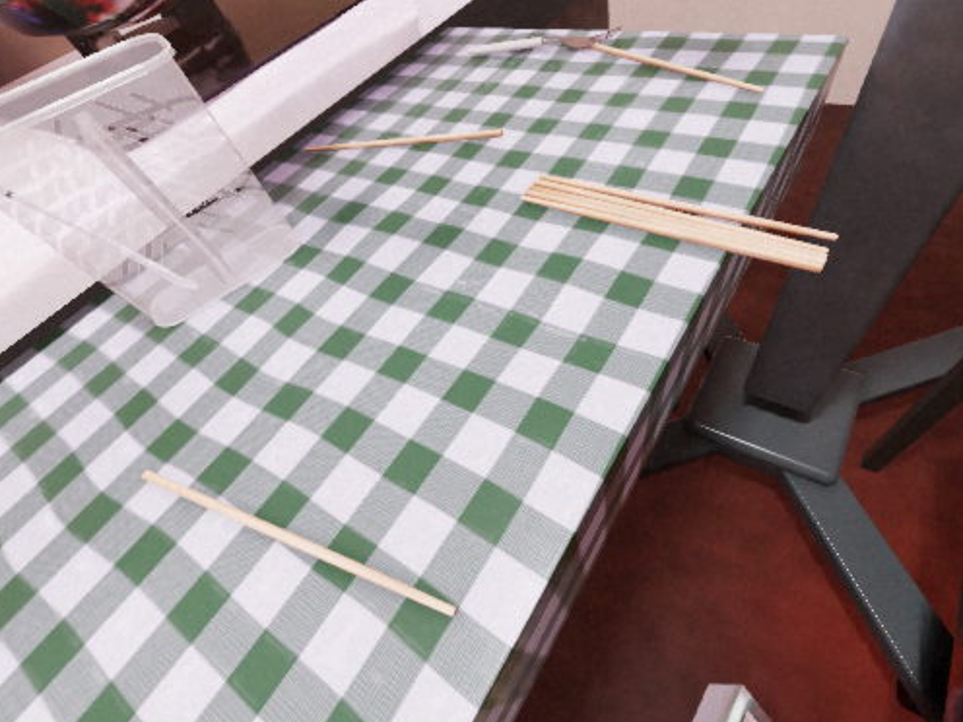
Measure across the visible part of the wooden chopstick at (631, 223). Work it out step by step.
Real span ≈ 23.9 cm
Edge pixels: (520, 198), (822, 267)
Span in pixels = √((822 - 520)² + (267 - 198)²) = 310 px
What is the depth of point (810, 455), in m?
0.811
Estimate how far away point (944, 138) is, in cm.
40.9
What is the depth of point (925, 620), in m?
0.673
